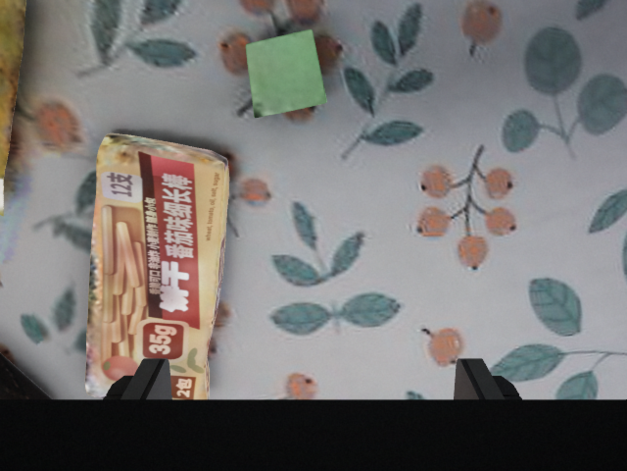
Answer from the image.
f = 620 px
Is the distance from the camera to the yellow snack box at (128, 319) smaller than the distance from the camera to the green cube at (294, 63)? Answer yes or no.
Answer: no
Quick sanity check: point (262, 217) more than 8.1 in out from the camera? Answer yes or no.
Answer: yes
Quick sanity check: point (477, 292) more than 11 in out from the camera? Answer yes or no.
Answer: yes
Point (199, 125) — depth in inches? Number only.
Answer: 14
How far does the camera sit from point (153, 182) in inches? Number only.
Answer: 13
